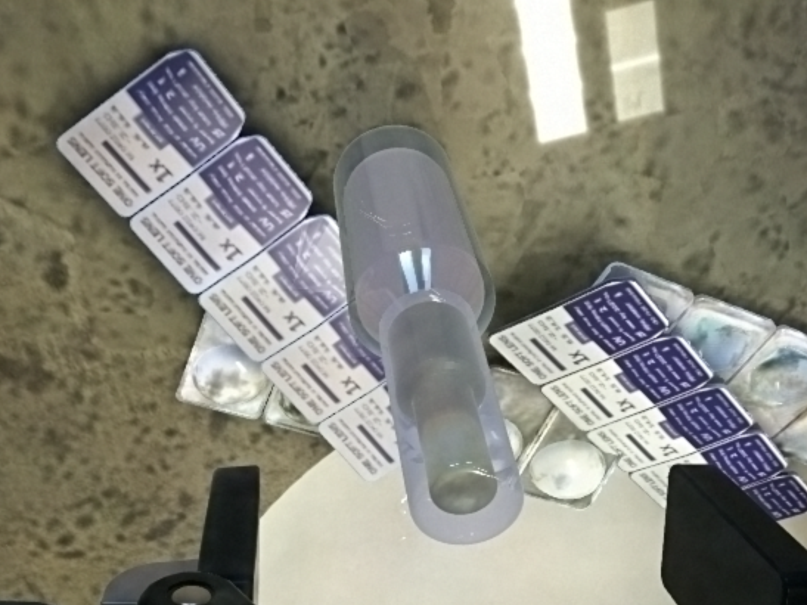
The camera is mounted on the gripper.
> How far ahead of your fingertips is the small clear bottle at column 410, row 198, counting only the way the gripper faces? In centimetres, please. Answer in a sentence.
The forward distance from the fingertips along the approach axis to the small clear bottle at column 410, row 198 is 7.8 centimetres.
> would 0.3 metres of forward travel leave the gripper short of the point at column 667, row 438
No
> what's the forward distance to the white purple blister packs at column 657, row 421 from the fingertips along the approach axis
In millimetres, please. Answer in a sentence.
For the fingertips to be even with the white purple blister packs at column 657, row 421, the arm must advance 142 millimetres.
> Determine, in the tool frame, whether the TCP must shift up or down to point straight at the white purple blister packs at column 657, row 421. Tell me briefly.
Move down.
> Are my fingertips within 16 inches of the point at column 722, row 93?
Yes
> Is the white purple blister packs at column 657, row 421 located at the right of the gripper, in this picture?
Yes
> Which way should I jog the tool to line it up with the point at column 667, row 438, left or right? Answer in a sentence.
To reach the point at column 667, row 438, the hand has to go right.
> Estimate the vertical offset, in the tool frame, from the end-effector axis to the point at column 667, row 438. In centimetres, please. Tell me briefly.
Move the gripper 4.8 centimetres down.
